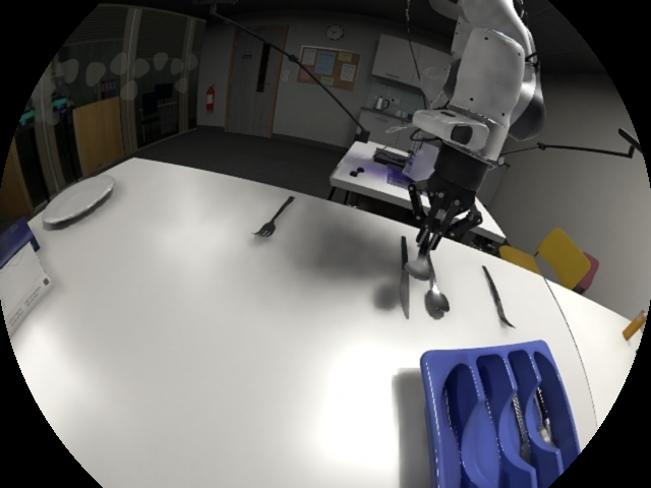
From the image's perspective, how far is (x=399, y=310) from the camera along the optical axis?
31.4 cm

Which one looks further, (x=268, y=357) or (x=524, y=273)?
(x=524, y=273)

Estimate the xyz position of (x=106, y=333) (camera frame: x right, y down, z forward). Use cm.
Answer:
(-28.0, 11.5, 17.7)

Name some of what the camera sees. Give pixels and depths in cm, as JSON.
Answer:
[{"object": "yellow chair", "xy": [561, 260], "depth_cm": 94.5}, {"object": "white plate", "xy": [80, 191], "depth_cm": 38.0}, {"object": "spoon", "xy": [419, 269], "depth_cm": 31.6}, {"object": "black-handled knife", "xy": [405, 285], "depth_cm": 35.5}, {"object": "blue rack", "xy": [476, 390], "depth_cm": 17.5}]

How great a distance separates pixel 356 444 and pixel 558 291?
755 millimetres

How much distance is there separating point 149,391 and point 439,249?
0.56 metres

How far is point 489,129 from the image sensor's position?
193 millimetres

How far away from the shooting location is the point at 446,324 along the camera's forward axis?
0.992 ft

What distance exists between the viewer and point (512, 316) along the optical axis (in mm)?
331

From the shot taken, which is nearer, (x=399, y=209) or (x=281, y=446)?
(x=281, y=446)

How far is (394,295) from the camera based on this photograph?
0.34 meters

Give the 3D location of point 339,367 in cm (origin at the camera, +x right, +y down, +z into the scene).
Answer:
(1.6, 14.0, 23.2)

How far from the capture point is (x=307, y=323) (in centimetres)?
27.3

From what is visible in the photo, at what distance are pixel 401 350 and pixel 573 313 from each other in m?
0.65

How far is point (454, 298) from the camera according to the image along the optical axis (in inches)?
13.83

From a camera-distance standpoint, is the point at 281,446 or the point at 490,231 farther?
the point at 490,231

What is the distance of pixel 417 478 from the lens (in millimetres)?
128

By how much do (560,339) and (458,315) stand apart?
0.34 metres
